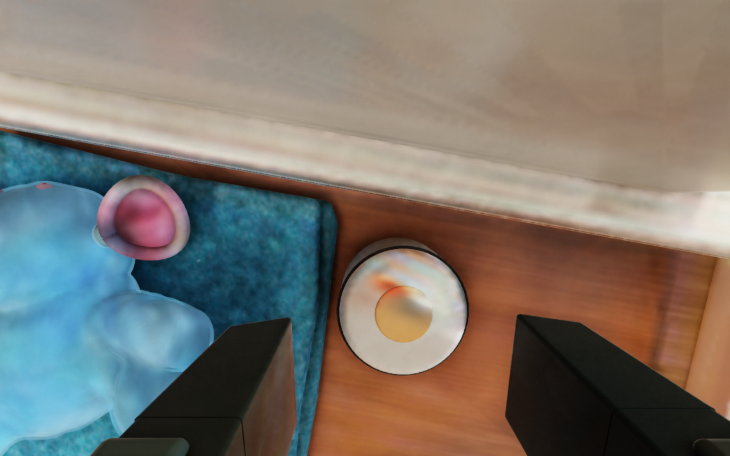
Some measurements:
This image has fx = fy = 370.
> What distance separates point (450,223) from the camera? Tell me briefly.
Roughly 11.2 cm.
> Looking at this photo, what's the depth of point (526,359)? Tell me briefly.
Its depth is about 7.3 cm.
> Quick one: point (354,0) nearer the lens than point (709,212)?
Yes
